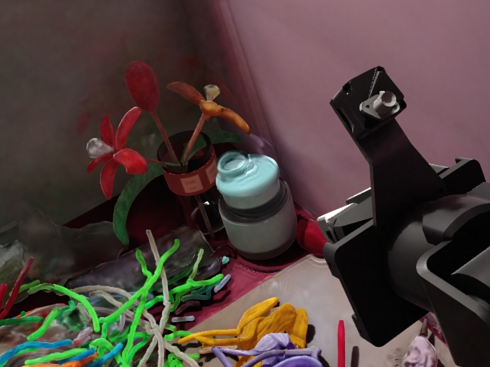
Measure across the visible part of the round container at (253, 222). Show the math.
Real size ≈ 7.8 cm
Endpoints: (226, 231), (295, 211)
Apparent size = √((295 - 226)² + (231 - 211)²) = 72 px
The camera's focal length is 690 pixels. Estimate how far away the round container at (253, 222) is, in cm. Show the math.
Distance from the camera = focal length × real size / apparent size = 690 × 7.8 / 72 = 74.8 cm
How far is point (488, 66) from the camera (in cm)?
40.5
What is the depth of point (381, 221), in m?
0.36
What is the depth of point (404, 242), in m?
0.35
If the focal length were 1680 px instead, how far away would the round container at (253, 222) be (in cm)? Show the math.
Distance from the camera = focal length × real size / apparent size = 1680 × 7.8 / 72 = 182.0 cm
